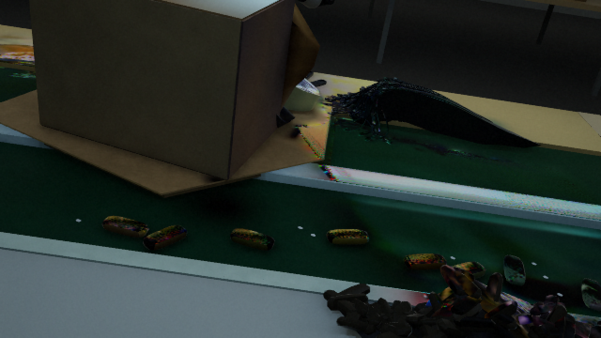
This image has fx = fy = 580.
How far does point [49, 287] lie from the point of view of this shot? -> The camera depth at point [49, 287] is 1.02 m.
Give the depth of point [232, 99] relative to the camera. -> From the look of it, point [232, 99] is 1.27 m from the camera.
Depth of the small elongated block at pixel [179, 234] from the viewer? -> Relative to the camera, the small elongated block at pixel [179, 234] sits at a depth of 1.19 m.
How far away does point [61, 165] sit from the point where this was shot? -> From where the picture was taken, point [61, 165] is about 1.39 m away.
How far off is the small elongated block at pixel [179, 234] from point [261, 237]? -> In the real scene, point [261, 237] and the small elongated block at pixel [179, 234] are separated by 0.17 m, point to point.
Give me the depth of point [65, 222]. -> Point [65, 222] has a depth from the camera of 1.20 m.
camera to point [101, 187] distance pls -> From the viewpoint of this photo, point [101, 187] is 1.33 m away.
